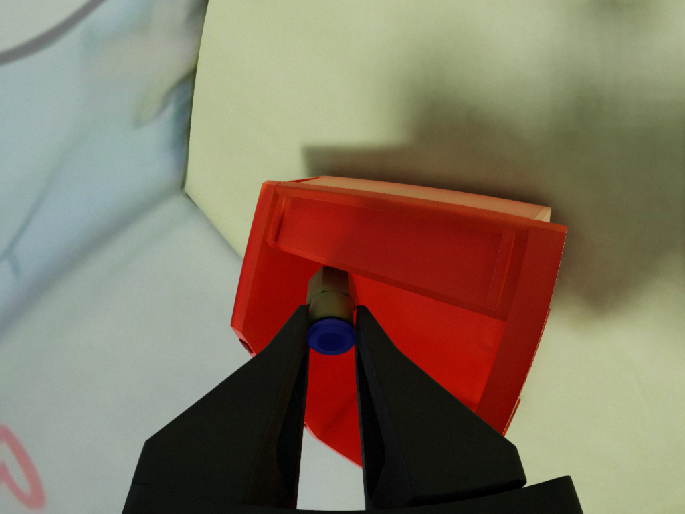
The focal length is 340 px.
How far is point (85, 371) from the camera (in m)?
0.193
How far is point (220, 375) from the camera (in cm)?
23.6
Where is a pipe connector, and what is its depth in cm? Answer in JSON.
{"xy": [332, 328], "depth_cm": 9.9}
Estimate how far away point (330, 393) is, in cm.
18.8
